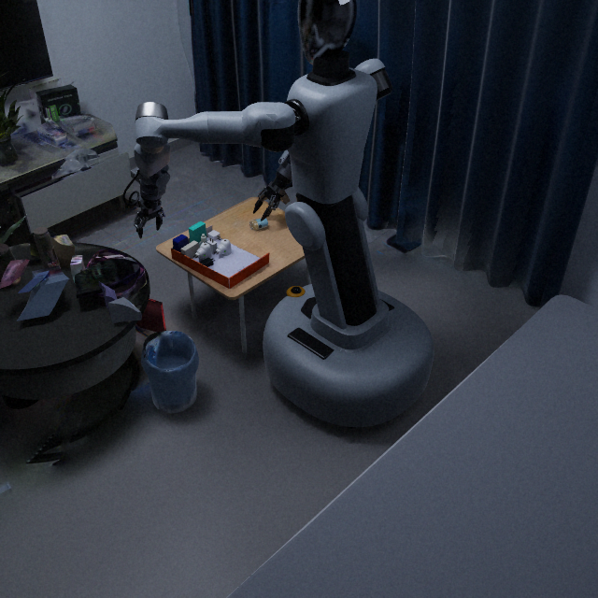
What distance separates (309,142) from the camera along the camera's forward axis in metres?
2.02

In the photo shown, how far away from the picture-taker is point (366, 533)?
5.504 ft

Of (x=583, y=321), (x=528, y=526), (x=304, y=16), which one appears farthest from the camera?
(x=583, y=321)

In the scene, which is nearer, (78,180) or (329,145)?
(329,145)

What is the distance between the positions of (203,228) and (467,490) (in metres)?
1.43

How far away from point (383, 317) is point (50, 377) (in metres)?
1.12

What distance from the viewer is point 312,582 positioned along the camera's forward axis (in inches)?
62.14

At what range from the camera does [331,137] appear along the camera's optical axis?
6.565ft

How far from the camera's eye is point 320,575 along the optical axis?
5.225ft

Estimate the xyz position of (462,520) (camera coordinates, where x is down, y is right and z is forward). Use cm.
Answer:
(54.4, 40.2, 170.5)

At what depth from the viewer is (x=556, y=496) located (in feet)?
5.78

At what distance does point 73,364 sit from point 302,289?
89.9cm

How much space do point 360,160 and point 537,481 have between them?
1060 millimetres

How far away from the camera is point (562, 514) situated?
1720 millimetres

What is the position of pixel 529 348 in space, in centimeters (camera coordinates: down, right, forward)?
(15.7, 72.5, 218.8)

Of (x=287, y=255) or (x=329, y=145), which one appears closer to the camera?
(x=329, y=145)

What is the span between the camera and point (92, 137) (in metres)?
3.32
